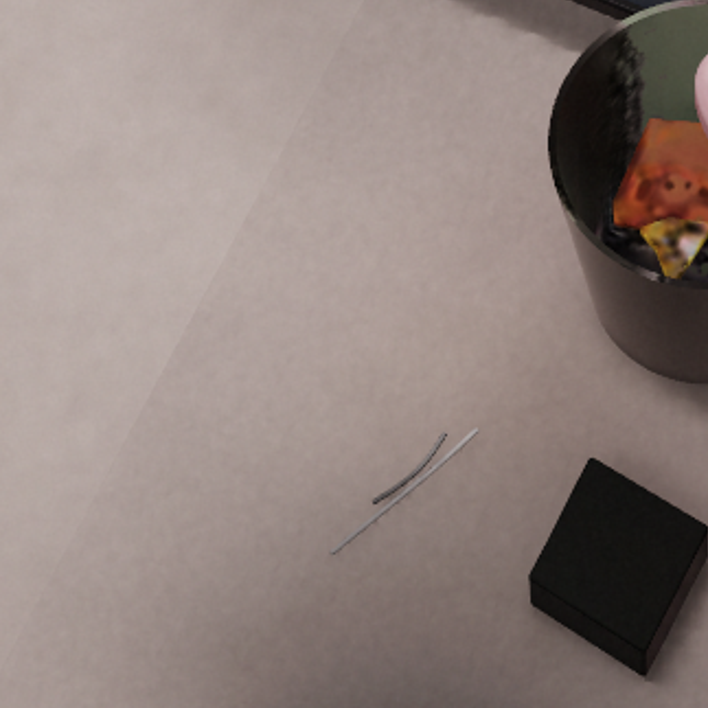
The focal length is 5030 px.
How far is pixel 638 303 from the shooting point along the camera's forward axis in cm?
448.9

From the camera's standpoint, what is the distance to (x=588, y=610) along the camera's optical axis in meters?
4.52

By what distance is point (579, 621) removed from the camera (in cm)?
454.2

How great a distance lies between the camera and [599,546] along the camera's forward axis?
454.0 centimetres

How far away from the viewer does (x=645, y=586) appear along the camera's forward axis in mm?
4523

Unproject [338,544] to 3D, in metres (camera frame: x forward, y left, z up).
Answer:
(4.625, 0.014, -0.175)

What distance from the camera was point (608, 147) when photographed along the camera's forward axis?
4637 millimetres

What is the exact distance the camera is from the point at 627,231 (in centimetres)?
473.2

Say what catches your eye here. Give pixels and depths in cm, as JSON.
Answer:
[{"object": "black block", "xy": [632, 540], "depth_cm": 454.1}]

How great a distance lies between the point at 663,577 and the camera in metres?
4.53
